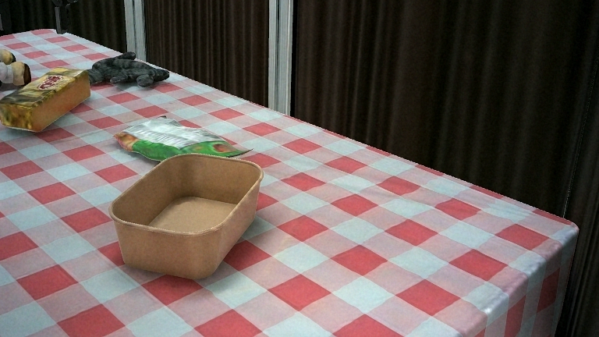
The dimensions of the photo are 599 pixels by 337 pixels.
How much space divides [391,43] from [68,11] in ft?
1.58

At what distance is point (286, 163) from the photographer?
0.85m

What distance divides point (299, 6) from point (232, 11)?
0.17m

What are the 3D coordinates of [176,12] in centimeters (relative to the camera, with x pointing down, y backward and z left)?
(-31.8, -136.1, 25.1)

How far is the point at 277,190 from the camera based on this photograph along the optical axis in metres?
0.78

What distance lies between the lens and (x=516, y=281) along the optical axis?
2.052ft

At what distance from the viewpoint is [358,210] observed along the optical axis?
742 mm

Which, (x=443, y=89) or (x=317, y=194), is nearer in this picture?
(x=317, y=194)

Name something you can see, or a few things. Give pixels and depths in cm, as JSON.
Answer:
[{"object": "gold snack package", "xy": [30, 114], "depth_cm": 89.3}, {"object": "dark grey glove", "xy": [144, 74], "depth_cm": 110.6}, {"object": "brown paper box", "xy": [177, 207], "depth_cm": 72.6}]

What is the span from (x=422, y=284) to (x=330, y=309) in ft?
0.32

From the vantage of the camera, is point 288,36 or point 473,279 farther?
point 288,36

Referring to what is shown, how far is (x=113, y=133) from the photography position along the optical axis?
0.92 metres

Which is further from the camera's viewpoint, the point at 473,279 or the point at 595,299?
the point at 473,279

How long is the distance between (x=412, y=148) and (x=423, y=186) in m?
0.31

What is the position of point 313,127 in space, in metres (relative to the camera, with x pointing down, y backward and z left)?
(-0.059, -0.966, -0.020)

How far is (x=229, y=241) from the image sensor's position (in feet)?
2.12

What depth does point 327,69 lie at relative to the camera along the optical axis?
1118mm

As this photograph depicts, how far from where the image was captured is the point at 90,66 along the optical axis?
120.6 cm
